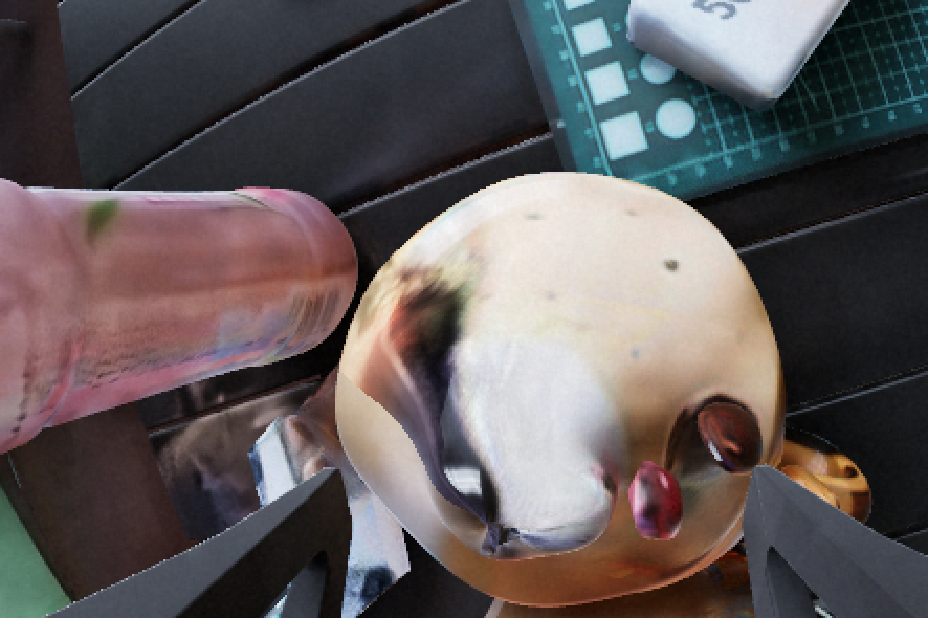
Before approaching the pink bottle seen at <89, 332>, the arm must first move 9.8 cm to the left and 2.3 cm up.
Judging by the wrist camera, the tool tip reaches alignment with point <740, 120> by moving up.
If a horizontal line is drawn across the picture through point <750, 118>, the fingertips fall below it.
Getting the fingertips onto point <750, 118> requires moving 6.6 cm to the right, 4.3 cm up and 12.8 cm forward.
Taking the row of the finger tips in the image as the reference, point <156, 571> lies below it.
